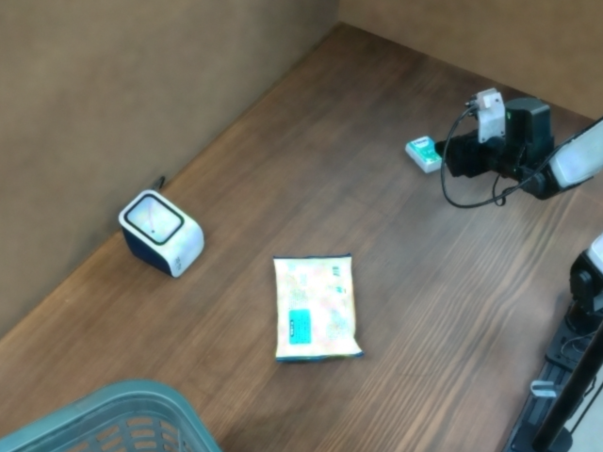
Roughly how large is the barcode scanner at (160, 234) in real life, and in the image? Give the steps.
True size ≈ 13.7 cm
Opposite edges: (125, 208), (193, 260)
Size in pixels = √((193 - 125)² + (260 - 208)²) = 86 px
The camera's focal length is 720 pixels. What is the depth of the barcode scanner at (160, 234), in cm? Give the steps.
Distance from the camera = focal length · true size / size in pixels = 720 · 13.7 / 86 = 114.7 cm
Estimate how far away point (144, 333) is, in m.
1.129
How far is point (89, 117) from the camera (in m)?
1.056
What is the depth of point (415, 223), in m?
1.312
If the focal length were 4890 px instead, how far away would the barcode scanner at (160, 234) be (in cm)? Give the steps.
Distance from the camera = focal length · true size / size in pixels = 4890 · 13.7 / 86 = 779.0 cm
